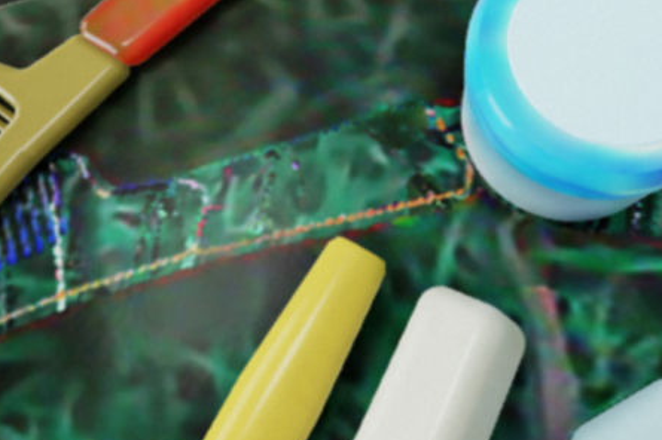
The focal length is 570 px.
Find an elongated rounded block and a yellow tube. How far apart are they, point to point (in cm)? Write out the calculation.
Elongated rounded block: pixel (457, 411), depth ≈ 10.3 cm
Yellow tube: pixel (293, 345), depth ≈ 11.4 cm
Difference across the image ≈ 3.3 cm
Depth difference = 11.4 − 10.3 = 1.1 cm
Straight-line distance = √(difference across the image² + depth difference²) = √(3.3² + 1.1²) = 3.5 cm
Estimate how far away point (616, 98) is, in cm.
10.5
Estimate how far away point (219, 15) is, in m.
0.160
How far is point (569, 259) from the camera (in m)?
0.137
